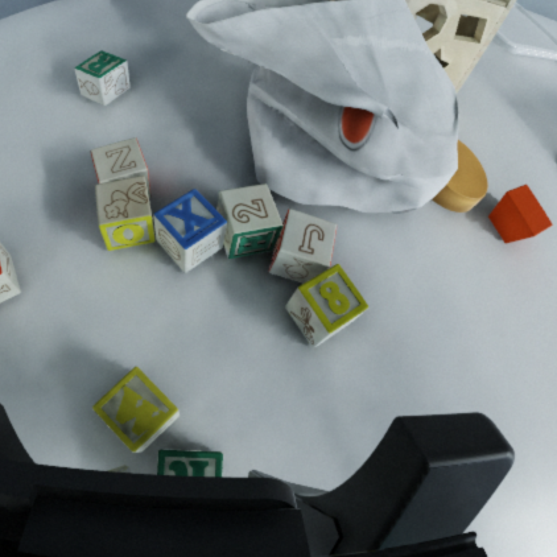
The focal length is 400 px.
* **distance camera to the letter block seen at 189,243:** 205 mm
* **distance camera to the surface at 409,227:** 285 mm
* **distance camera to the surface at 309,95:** 246 mm
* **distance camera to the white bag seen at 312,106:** 242 mm
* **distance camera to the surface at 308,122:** 239 mm
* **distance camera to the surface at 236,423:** 202 mm
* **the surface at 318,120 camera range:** 237 mm
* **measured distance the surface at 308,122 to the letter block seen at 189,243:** 110 mm
